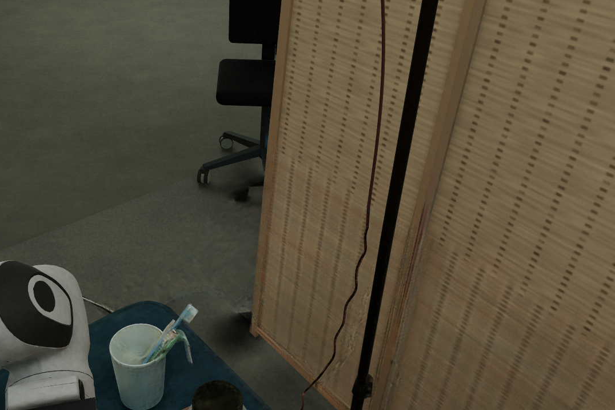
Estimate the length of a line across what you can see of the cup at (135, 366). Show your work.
Actual span ~ 7.1 cm
Endpoints: (113, 369), (165, 364)
Apparent span = sqrt((165 - 113)**2 + (369 - 364)**2) = 52 px
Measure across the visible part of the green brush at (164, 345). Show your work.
Actual span ~ 4.8 cm
Endpoints: (154, 360), (175, 331)
Apparent span = sqrt((175 - 154)**2 + (360 - 331)**2) = 36 px
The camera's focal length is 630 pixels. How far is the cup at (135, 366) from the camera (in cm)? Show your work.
Depth = focal length * actual span / apparent span = 630 * 7.1 / 52 = 86.0 cm
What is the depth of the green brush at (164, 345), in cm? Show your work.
Depth = focal length * actual span / apparent span = 630 * 4.8 / 36 = 84.0 cm
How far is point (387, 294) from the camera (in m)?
1.519
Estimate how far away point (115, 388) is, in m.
0.948
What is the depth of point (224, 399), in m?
0.813
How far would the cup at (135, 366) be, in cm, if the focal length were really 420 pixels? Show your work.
Depth = focal length * actual span / apparent span = 420 * 7.1 / 52 = 57.3 cm
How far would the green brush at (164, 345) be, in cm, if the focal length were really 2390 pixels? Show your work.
Depth = focal length * actual span / apparent span = 2390 * 4.8 / 36 = 318.7 cm
